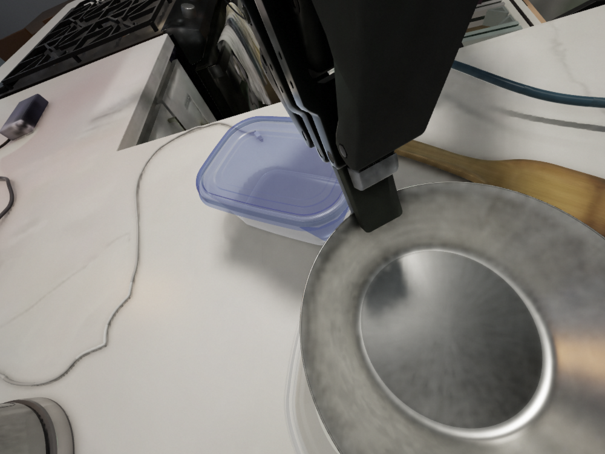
### which one is more distant the surface at [284, 96] or the black power adapter at [20, 125]
Options: the black power adapter at [20, 125] | the surface at [284, 96]
the black power adapter at [20, 125]

### From the black power adapter at [20, 125], how far is the surface at [179, 152]?
Options: 53.4 centimetres | 26.0 centimetres
53.4 centimetres

### What's the distance to the surface at [179, 152] from the camera position?
Options: 70.6 centimetres | 125.2 centimetres | 39.8 centimetres
39.8 centimetres

### Please tell me the depth of the surface at [583, 442] as seen from the camera.
Options: 72.6 centimetres | 17.7 centimetres | 35.9 centimetres | 8.8 centimetres
8.8 centimetres

### Along the viewing direction, how far away is the surface at [526, 150]?
Options: 24.6 centimetres | 17.1 centimetres
24.6 centimetres

### what depth is the surface at [472, 132] at
Options: 9.0 centimetres | 15.7 centimetres | 47.5 centimetres | 27.3 centimetres
27.3 centimetres

### Guess how far the surface at [193, 259] is from the lens.
Options: 15.3 centimetres | 98.0 centimetres | 52.7 centimetres | 28.4 centimetres
28.4 centimetres

